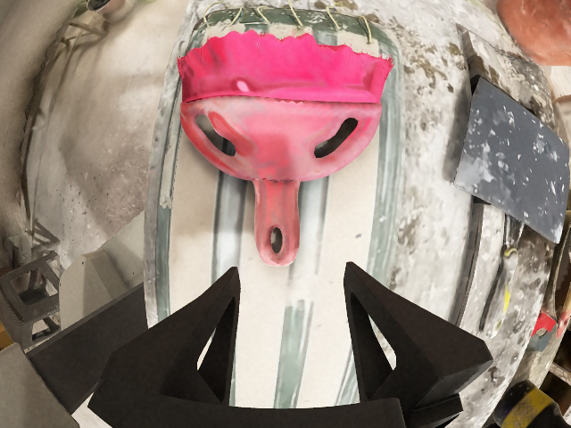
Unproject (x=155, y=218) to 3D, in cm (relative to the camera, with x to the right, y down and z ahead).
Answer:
(-12.7, 0.5, 21.8)

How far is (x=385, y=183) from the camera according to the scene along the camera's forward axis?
197 millimetres

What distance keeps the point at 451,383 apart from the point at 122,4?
1697mm

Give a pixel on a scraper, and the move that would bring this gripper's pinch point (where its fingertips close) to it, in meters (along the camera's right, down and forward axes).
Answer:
[497,305], offset (0.230, 0.071, 0.070)

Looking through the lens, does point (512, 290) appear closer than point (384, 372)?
No

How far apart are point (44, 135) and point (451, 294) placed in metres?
1.84

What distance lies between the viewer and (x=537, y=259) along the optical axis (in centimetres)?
19.0

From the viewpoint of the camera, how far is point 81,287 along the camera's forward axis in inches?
20.70

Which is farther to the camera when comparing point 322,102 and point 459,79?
point 459,79

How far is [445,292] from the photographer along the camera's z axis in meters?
0.22

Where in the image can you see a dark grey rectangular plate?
(533, 154)

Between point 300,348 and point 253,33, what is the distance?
10.54 inches

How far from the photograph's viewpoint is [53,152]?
3.000 ft

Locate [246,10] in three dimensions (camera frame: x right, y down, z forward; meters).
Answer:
(-0.039, -0.205, 0.187)

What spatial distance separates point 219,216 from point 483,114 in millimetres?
286

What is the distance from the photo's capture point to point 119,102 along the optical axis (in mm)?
906

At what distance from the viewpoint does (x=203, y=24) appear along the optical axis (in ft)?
0.62

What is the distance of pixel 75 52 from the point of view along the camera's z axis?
882 mm

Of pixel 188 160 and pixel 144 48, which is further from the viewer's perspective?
pixel 144 48

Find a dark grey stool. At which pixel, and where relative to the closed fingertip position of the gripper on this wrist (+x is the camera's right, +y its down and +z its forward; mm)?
(37, 305), offset (-1093, 373, 520)
